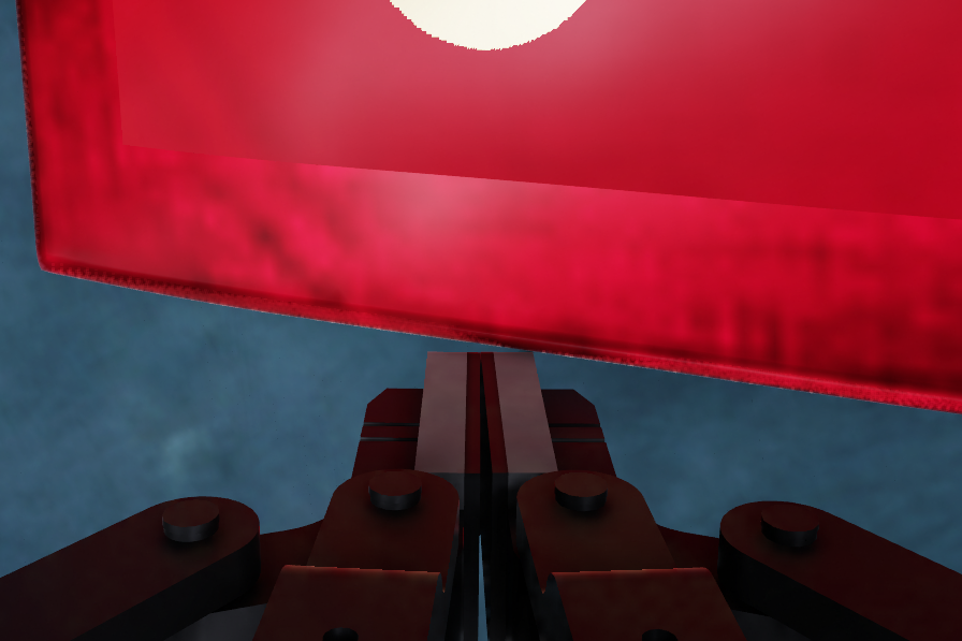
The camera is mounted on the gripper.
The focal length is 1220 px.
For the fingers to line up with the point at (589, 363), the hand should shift 2 cm to the right.
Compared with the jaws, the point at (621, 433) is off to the right.
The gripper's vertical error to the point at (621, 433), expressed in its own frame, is 3 cm down.
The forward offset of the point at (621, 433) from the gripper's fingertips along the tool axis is 7 cm.
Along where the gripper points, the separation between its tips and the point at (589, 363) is 7 cm.
